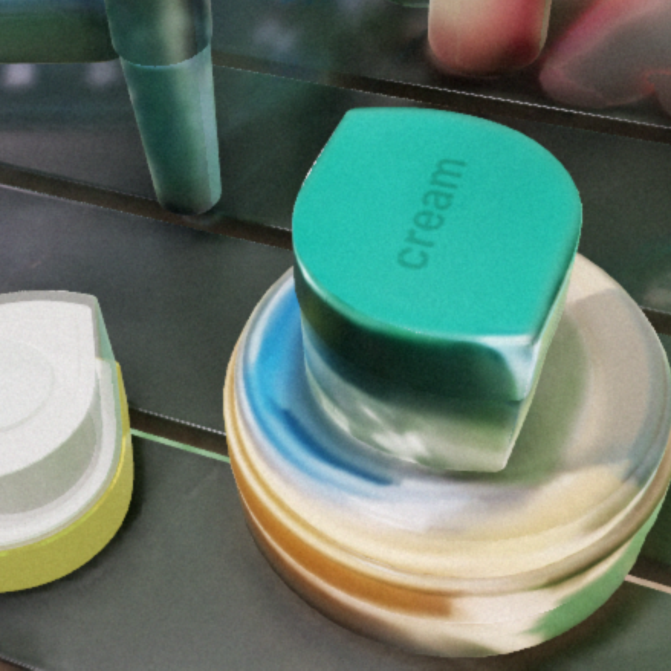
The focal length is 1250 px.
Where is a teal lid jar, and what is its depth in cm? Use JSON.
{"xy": [413, 414], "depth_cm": 20.7}
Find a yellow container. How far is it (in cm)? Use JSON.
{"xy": [103, 517], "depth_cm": 25.4}
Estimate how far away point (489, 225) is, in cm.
20.2
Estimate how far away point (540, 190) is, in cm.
20.6
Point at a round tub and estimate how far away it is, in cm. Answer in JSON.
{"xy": [424, 566], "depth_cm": 21.4}
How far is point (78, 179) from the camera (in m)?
0.338
